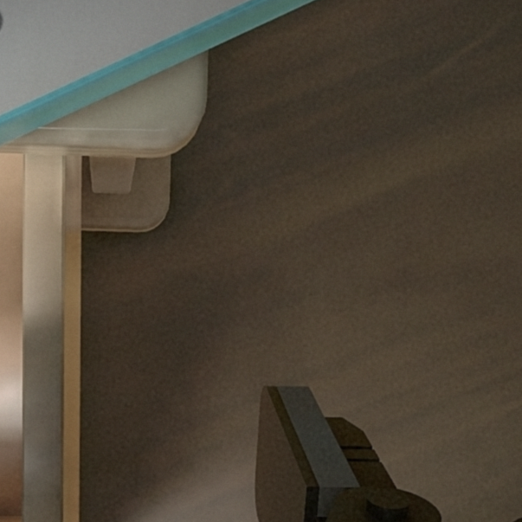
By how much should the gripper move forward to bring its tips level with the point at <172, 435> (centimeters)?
7.1
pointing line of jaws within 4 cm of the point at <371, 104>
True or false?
False.
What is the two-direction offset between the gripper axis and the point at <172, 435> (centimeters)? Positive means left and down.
(-1.6, 3.0)
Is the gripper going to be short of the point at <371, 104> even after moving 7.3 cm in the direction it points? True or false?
True.
